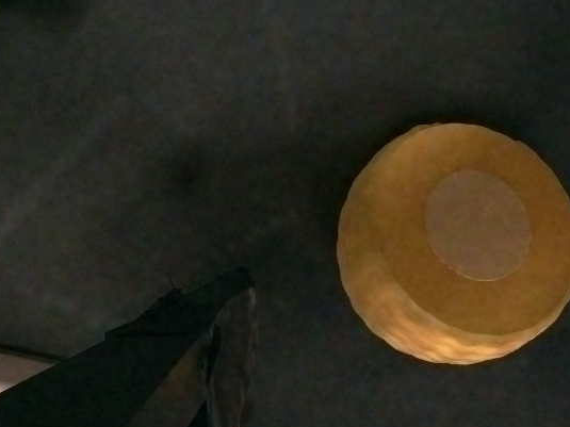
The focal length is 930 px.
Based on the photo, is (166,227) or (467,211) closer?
(467,211)

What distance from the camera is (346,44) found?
140mm

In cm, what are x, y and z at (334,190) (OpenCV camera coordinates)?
(0.9, -0.4, 16.4)

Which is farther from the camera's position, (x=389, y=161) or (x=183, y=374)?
(x=389, y=161)

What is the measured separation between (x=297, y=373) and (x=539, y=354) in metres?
0.060

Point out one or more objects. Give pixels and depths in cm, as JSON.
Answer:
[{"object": "yellow orange toy food", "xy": [484, 281], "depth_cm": 13.7}]

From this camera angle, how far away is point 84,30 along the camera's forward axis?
132 millimetres

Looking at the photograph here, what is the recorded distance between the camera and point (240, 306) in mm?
135

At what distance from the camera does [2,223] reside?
0.517 ft

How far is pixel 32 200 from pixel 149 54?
0.114 ft

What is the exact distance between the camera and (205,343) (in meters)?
0.118

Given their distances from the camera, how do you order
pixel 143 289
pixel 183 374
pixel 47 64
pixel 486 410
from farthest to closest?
pixel 486 410
pixel 143 289
pixel 47 64
pixel 183 374

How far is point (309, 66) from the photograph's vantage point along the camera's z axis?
0.466 feet

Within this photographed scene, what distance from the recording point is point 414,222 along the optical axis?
0.138 m

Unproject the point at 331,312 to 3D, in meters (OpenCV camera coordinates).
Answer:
(0.010, 0.020, 0.192)

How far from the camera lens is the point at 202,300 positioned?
0.419 ft

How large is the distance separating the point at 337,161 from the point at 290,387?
2.83 inches
